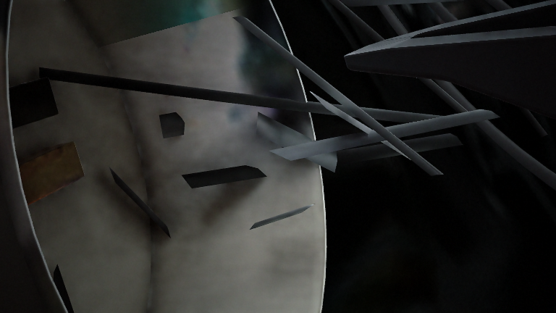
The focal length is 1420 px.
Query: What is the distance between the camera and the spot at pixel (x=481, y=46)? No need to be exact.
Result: Roughly 28 cm from the viewpoint.
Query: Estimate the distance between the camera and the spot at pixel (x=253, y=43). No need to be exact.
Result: It's about 43 cm away.
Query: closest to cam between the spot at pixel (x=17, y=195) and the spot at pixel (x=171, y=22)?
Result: The spot at pixel (x=17, y=195) is closer to the camera.
